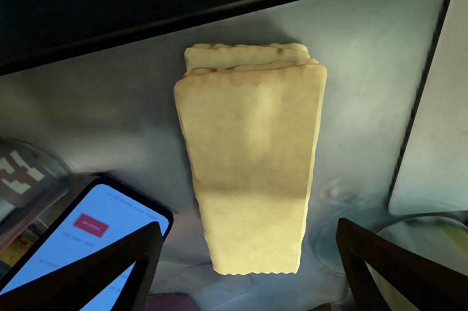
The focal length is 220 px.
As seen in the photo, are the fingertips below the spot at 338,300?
no
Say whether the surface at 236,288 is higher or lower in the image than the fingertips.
lower
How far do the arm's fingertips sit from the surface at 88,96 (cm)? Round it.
approx. 15 centimetres
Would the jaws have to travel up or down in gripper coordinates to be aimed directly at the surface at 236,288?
down
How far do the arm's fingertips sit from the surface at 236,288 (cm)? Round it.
approx. 25 centimetres
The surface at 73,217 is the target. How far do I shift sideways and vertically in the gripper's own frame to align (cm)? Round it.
left by 14 centimetres, down by 3 centimetres
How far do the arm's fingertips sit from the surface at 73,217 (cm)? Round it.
approx. 15 centimetres
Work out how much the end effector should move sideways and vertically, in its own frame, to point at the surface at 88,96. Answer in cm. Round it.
left by 12 centimetres, up by 5 centimetres
